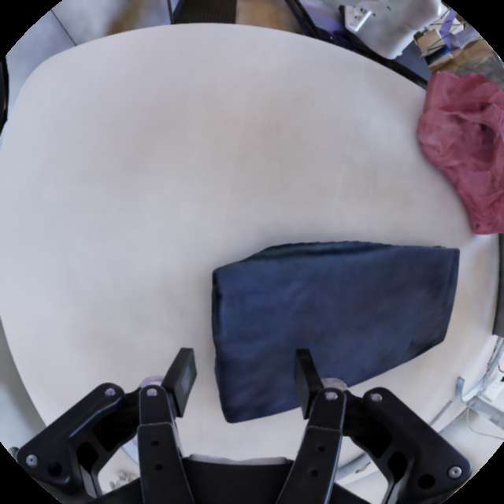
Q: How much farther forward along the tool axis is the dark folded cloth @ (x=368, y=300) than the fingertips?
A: 2.9 cm
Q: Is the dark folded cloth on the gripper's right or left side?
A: right
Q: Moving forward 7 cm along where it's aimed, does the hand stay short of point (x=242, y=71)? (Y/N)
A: N
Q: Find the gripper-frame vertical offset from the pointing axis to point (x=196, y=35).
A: up 27.5 cm
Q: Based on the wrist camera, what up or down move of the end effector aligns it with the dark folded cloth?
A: up 2.5 cm
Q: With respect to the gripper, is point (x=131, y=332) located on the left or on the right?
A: left
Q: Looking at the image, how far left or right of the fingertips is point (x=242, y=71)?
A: left 0.4 cm
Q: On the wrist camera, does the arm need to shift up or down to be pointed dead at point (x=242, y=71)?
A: up
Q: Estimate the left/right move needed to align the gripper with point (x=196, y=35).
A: left 5.0 cm
